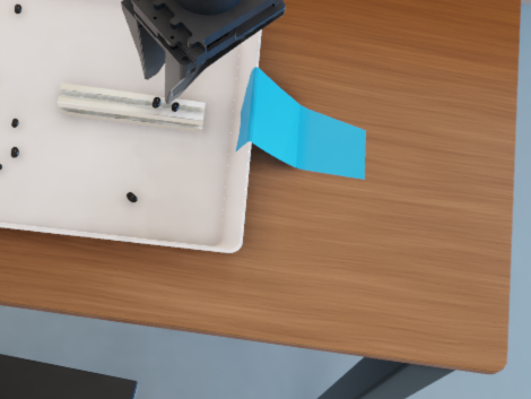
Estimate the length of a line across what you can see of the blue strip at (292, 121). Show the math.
Physical size ≈ 11.7 cm
Endpoints: (242, 108), (364, 140)
Apparent size = √((364 - 242)² + (140 - 108)²) = 126 px
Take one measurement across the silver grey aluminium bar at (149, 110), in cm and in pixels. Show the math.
Physical size ≈ 12.1 cm
Endpoints: (58, 98), (203, 117)
Apparent size = √((203 - 58)² + (117 - 98)²) = 146 px
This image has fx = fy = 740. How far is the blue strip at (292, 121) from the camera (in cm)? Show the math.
Depth = focal length × physical size / apparent size = 740 × 11.7 / 126 = 68.7 cm
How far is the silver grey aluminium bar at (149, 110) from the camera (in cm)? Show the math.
Depth = focal length × physical size / apparent size = 740 × 12.1 / 146 = 61.3 cm
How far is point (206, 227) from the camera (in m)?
0.611
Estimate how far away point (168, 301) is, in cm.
58.5
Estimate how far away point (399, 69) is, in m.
0.707
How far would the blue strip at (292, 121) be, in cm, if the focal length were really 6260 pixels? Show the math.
Depth = focal length × physical size / apparent size = 6260 × 11.7 / 126 = 581.3 cm
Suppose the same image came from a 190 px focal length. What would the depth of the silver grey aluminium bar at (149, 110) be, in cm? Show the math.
Depth = focal length × physical size / apparent size = 190 × 12.1 / 146 = 15.7 cm
